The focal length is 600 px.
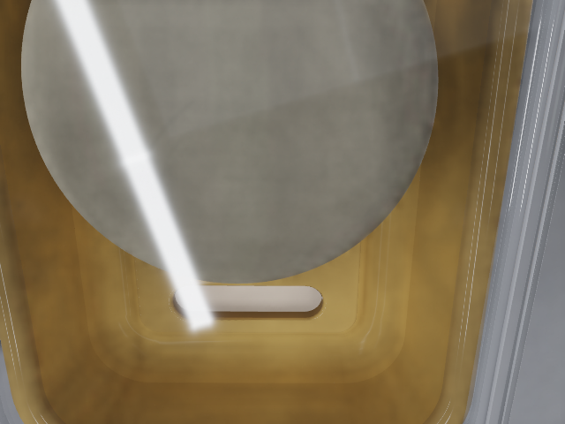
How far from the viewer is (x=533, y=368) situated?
0.157 metres

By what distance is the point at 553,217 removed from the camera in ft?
0.463

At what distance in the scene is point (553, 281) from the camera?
0.147 m

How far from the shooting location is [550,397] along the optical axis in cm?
16.1

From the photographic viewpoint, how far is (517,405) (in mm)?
162

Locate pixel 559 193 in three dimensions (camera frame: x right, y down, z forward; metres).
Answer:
(0.064, -0.004, 0.139)

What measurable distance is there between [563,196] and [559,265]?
0.018 meters

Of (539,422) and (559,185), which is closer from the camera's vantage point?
(559,185)

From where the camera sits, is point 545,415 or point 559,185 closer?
point 559,185

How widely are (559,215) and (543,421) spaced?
6.1 cm

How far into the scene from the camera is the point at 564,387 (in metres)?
0.159

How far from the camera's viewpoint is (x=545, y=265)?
146 millimetres

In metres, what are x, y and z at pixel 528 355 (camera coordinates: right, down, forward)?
(0.064, 0.037, 0.156)

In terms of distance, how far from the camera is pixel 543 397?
161 millimetres

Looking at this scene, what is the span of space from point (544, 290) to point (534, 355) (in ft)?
0.063

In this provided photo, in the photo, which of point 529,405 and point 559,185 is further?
point 529,405

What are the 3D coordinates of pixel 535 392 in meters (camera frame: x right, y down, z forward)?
(0.067, 0.048, 0.160)

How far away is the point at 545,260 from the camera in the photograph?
145mm
